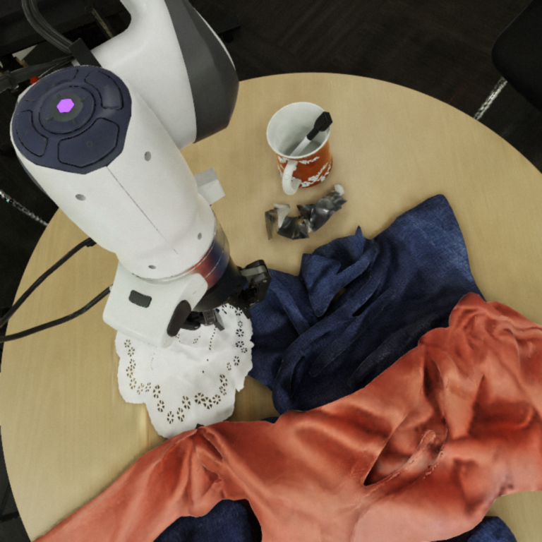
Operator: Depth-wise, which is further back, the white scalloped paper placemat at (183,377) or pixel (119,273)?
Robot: the white scalloped paper placemat at (183,377)
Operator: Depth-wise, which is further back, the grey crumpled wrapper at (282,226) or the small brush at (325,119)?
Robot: the grey crumpled wrapper
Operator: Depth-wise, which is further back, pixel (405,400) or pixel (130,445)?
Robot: pixel (130,445)
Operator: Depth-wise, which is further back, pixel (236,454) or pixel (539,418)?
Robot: pixel (236,454)
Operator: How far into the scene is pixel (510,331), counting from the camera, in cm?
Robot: about 41.2 cm
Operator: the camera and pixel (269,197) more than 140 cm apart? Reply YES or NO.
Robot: NO
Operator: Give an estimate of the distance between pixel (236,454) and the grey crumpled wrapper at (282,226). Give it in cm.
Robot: about 32.7 cm
